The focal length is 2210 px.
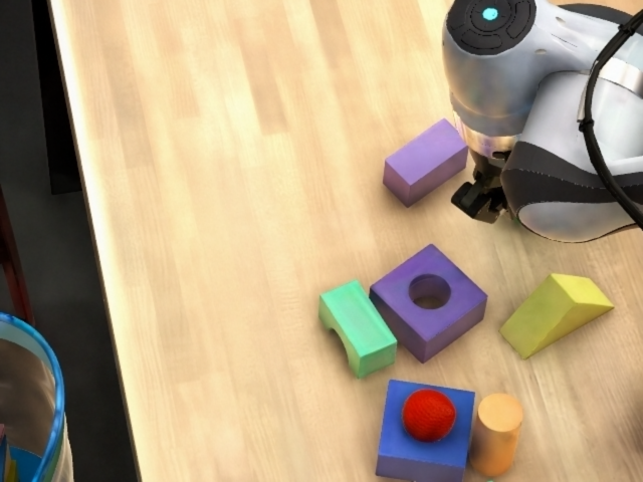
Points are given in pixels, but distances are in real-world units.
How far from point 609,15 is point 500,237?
0.371 metres

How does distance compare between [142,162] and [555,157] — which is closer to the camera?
[555,157]

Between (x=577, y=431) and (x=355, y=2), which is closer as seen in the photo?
(x=577, y=431)

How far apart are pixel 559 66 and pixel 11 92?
180.3 cm

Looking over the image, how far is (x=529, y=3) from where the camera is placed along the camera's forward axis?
168.8 cm

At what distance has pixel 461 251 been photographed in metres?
2.033

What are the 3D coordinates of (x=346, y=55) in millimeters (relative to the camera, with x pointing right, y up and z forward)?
(24, 181, 2158)

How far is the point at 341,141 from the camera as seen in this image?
82.64 inches

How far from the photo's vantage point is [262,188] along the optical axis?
2064mm

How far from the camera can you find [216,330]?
6.476 ft

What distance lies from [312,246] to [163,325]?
0.528ft

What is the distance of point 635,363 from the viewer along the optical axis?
1.973 m

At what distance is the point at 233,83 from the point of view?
6.997 ft

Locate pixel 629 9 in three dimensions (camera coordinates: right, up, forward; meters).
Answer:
(0.308, 0.231, 2.206)

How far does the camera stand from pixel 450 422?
1.856 meters

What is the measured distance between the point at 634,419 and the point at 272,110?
46.2 centimetres

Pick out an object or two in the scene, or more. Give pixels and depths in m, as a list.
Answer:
- orange cylinder block [491, 456]: 1.874 m
- small green block [373, 352]: 1.924 m
- small plain purple block [440, 145]: 2.053 m
- yellow triangular block [536, 321]: 1.963 m
- red strawberry [420, 424]: 1.858 m

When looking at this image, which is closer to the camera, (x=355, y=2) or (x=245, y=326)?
(x=245, y=326)
